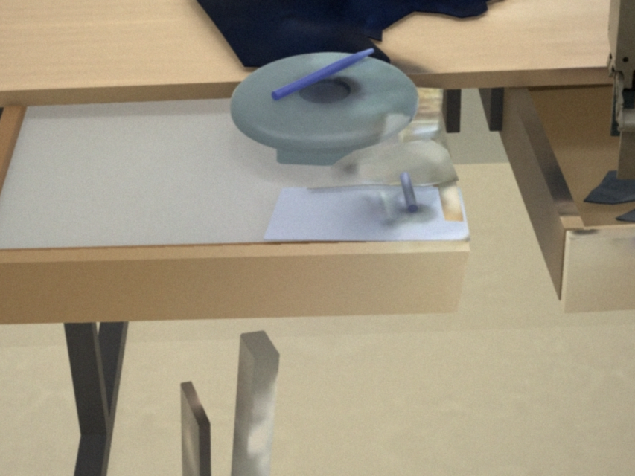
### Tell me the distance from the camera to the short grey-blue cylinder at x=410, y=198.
3.9 feet

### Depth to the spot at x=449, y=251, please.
3.7 feet

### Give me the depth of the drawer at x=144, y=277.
3.8 feet

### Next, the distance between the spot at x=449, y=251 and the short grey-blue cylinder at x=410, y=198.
0.2 feet

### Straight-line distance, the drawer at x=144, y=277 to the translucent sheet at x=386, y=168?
0.8 feet

